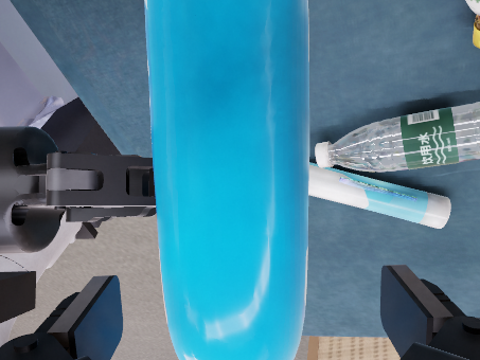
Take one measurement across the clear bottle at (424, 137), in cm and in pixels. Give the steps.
True size ≈ 6.4 cm
Edge pixels: (420, 112), (429, 167)
Size in the image = √((429 - 420)² + (167 - 112)²) = 56 px
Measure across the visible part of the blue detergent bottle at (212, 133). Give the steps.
True size ≈ 5.5 cm
Edge pixels: (151, 134), (309, 132)
Size in the image = √((309 - 151)² + (134 - 132)²) = 158 px
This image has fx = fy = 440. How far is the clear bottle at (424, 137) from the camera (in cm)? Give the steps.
Distance from the camera = focal length · true size / size in the image = 440 · 6.4 / 56 = 50.3 cm
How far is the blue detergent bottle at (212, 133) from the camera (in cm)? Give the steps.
Distance from the camera = focal length · true size / size in the image = 440 · 5.5 / 158 = 15.3 cm
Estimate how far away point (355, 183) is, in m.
0.591
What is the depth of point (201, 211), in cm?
14.6
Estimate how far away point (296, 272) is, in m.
0.160
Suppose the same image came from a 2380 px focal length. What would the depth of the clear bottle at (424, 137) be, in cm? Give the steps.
Distance from the camera = focal length · true size / size in the image = 2380 · 6.4 / 56 = 272.0 cm
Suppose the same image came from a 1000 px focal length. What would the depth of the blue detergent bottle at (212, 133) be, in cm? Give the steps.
Distance from the camera = focal length · true size / size in the image = 1000 · 5.5 / 158 = 34.8 cm
